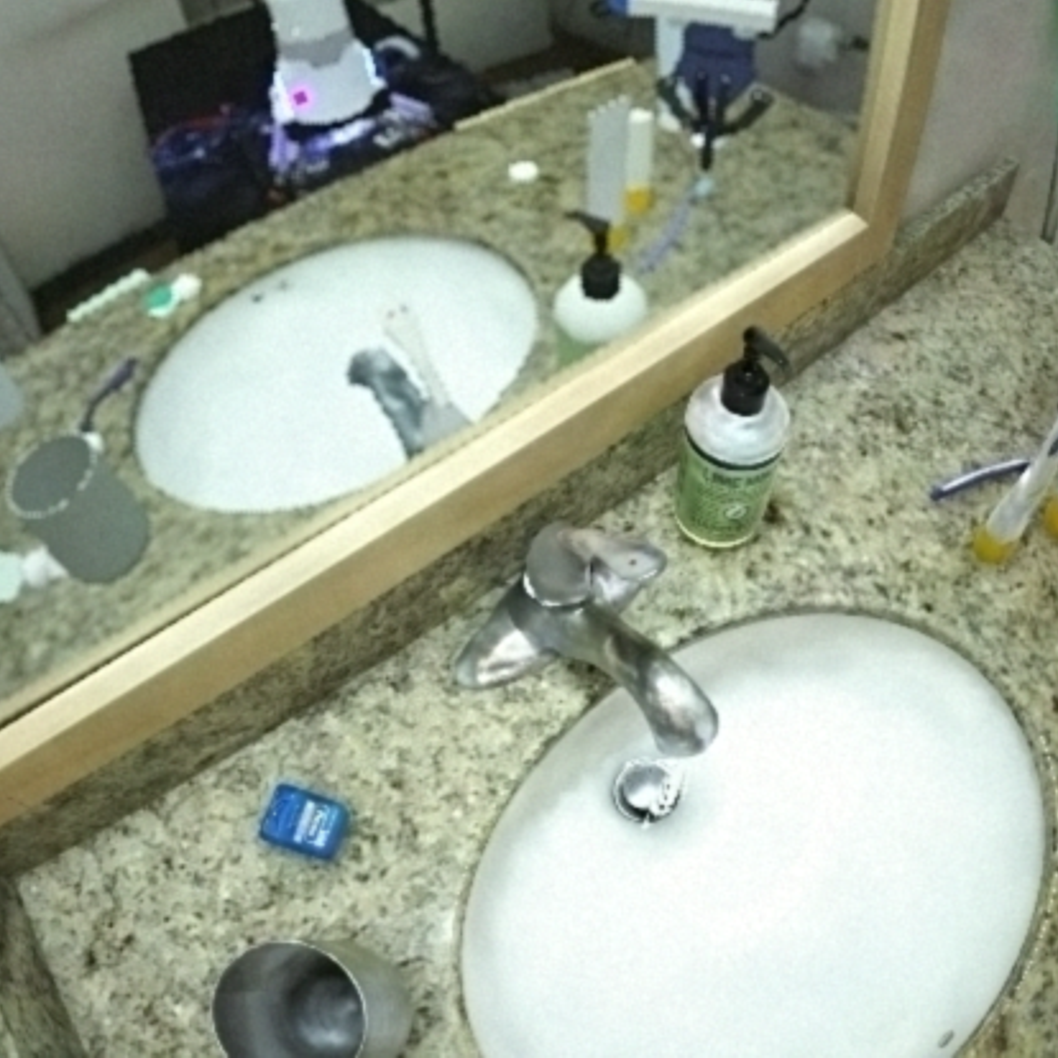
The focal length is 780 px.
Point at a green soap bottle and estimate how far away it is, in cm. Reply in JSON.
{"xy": [732, 474], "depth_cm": 46.5}
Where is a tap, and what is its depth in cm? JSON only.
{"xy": [512, 624], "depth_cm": 50.0}
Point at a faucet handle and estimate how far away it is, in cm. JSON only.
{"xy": [566, 576], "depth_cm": 44.1}
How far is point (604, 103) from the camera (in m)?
0.34
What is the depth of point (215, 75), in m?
0.23
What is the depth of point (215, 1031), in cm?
28.2
